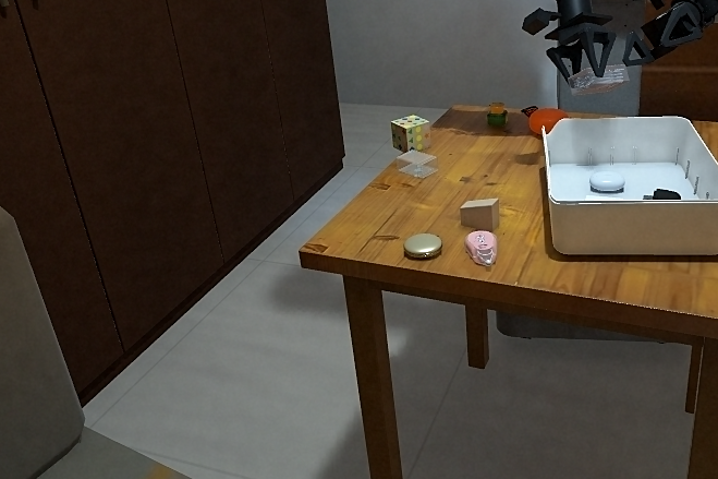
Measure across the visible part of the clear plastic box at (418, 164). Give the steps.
Real span: about 7.8 cm
Edge pixels: (396, 158), (437, 170)
Span in pixels = sqrt((437 - 396)^2 + (170 - 158)^2) = 43 px
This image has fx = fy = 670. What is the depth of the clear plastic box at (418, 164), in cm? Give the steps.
Distance from the camera = focal length * real span / span in pixels = 670 * 7.8 / 43 = 121.5 cm
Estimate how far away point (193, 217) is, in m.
2.013
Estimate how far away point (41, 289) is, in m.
1.533
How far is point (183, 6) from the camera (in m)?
1.902
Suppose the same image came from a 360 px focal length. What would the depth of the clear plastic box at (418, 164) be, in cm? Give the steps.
Distance from the camera = focal length * real span / span in pixels = 360 * 7.8 / 43 = 65.3 cm
